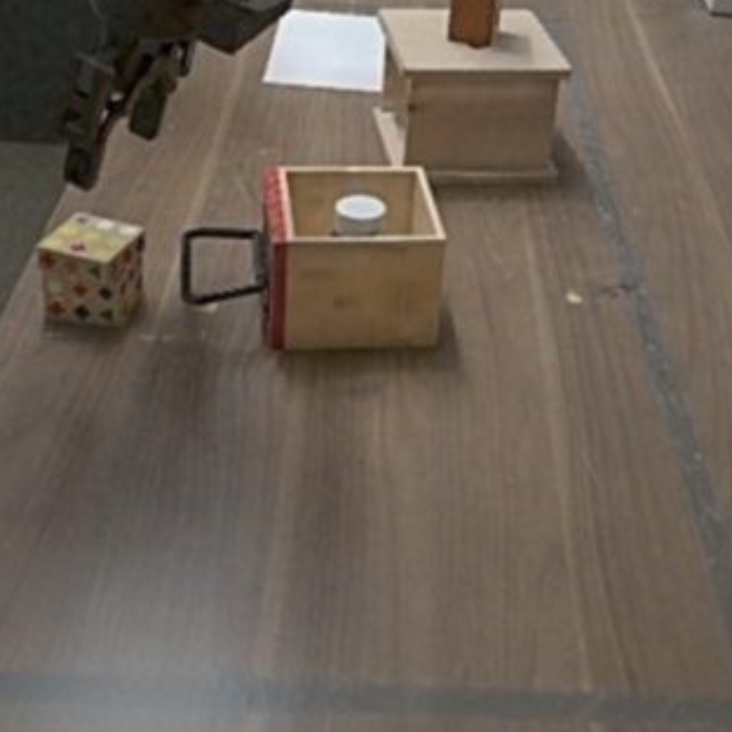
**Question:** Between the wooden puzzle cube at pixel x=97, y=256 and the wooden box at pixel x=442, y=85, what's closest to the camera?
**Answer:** wooden puzzle cube

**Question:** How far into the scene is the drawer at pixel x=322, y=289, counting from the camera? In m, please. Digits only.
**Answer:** 0.955

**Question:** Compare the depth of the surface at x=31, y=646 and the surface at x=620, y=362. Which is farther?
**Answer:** surface at x=620, y=362

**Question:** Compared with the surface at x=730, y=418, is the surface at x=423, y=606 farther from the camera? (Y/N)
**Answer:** N

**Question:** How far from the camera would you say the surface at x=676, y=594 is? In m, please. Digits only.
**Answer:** 0.796

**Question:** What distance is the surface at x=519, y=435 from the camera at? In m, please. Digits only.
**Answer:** 0.913

